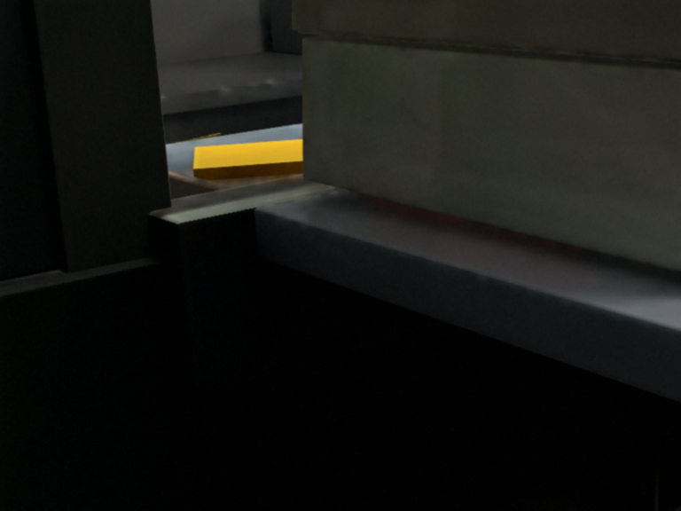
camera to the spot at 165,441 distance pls About 53.1 centimeters.
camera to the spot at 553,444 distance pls About 66.5 centimeters.
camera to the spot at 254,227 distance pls About 51.8 centimeters.
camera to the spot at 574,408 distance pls About 66.9 centimeters.
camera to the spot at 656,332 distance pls About 34.1 centimeters.
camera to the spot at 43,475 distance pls About 50.2 centimeters.
